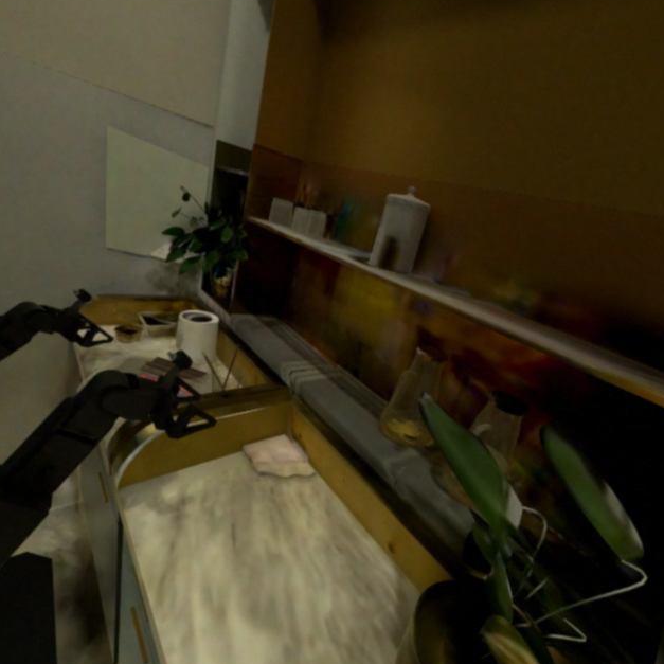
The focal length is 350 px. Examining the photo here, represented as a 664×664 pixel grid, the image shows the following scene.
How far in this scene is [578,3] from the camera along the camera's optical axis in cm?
61.5

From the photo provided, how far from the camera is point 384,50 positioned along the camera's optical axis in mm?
967

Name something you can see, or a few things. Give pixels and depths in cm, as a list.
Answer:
- green leafy plant (219, 265): 146.8 cm
- canister (404, 223): 81.5 cm

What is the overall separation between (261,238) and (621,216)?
41.63 inches

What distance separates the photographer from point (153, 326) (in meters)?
1.378

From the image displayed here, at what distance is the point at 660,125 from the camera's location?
0.533m

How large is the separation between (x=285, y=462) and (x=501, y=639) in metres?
0.591

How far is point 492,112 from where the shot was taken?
2.431ft

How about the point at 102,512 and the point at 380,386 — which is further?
the point at 102,512

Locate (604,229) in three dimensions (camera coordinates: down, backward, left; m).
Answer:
(-0.180, -0.593, -0.477)

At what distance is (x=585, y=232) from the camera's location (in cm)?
61.5

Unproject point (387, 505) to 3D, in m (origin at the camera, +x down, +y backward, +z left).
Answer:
(0.358, -0.714, -0.114)

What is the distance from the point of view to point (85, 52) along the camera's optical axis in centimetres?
112.9

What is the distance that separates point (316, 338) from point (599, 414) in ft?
2.811

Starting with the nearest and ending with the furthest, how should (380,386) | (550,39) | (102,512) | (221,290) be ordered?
1. (550,39)
2. (380,386)
3. (102,512)
4. (221,290)

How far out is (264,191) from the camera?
1246 millimetres

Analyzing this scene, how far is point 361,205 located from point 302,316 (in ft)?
1.496

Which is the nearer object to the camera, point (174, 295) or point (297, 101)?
point (297, 101)
